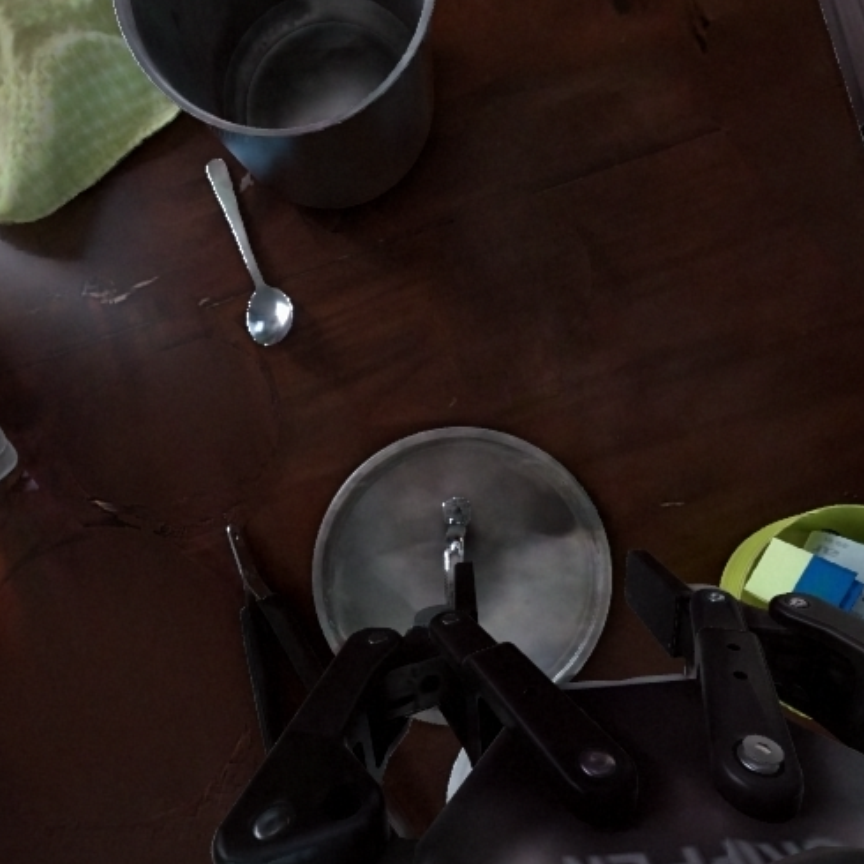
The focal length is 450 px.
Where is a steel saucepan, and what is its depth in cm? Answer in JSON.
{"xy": [311, 57], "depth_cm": 28.6}
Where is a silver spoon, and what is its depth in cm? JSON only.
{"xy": [274, 321], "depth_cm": 28.9}
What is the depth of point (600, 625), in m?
0.286
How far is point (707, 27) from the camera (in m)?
0.286
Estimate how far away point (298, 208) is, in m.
0.293
